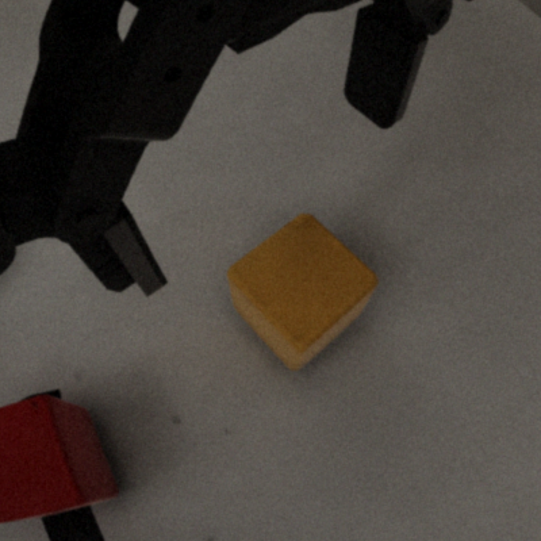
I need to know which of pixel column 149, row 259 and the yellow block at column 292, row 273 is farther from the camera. the yellow block at column 292, row 273
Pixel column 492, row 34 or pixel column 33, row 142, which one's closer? pixel column 33, row 142
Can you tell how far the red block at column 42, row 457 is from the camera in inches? roughly 5.6 in
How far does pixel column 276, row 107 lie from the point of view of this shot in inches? roughly 11.1 in
